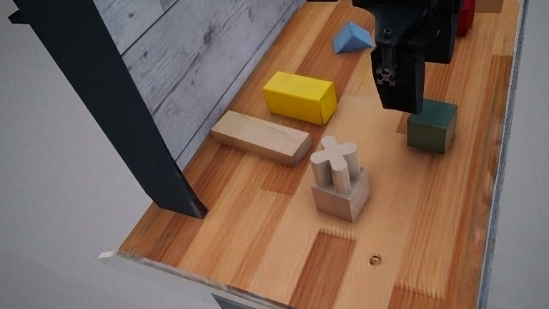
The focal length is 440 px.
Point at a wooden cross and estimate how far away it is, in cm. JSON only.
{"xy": [344, 155], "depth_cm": 28.8}
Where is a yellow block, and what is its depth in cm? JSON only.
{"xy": [290, 94], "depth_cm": 38.6}
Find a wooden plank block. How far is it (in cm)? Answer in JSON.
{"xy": [245, 139], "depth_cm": 38.0}
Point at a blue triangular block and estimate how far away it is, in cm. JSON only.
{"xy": [356, 40], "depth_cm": 45.0}
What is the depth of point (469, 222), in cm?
29.5
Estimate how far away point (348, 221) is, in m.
0.314
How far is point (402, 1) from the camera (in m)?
0.242
